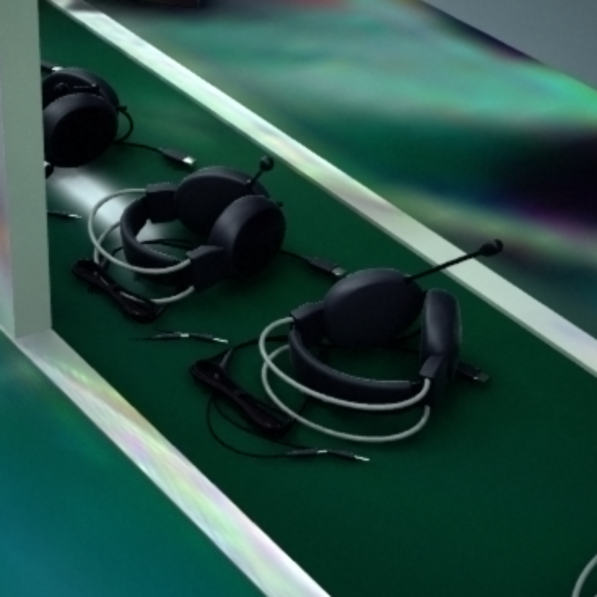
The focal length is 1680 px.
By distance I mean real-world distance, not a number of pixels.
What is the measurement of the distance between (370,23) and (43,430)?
3.266 feet

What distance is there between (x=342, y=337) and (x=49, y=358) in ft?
0.877

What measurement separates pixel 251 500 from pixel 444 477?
0.166 meters

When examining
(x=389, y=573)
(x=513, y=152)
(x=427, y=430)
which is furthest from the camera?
(x=513, y=152)

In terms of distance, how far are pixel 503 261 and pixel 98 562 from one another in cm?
60.7

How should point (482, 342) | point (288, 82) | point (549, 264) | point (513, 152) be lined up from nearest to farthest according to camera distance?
point (482, 342), point (549, 264), point (513, 152), point (288, 82)

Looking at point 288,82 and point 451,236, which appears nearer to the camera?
point 451,236

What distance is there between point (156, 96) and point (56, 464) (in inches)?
29.04

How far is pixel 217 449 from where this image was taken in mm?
1423

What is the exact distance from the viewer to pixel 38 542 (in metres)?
1.308

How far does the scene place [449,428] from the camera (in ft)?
4.797

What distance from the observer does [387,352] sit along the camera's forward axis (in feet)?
5.127

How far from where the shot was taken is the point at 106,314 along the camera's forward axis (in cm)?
159.9

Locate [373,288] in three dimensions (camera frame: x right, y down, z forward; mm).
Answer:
(68, -9, 1520)

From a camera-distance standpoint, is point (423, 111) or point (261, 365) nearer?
point (261, 365)

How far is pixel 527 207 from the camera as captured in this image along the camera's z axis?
1815 mm

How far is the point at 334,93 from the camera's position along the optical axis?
2.049 metres

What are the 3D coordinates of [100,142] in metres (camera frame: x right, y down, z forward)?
(-0.218, -0.171, 1.841)

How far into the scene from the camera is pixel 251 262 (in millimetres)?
1638

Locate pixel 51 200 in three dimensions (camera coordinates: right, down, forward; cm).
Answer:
(-26.3, -10.4, 178.8)

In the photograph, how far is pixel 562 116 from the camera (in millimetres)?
2019

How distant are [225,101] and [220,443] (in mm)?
681

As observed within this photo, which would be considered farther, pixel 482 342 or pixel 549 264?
pixel 549 264
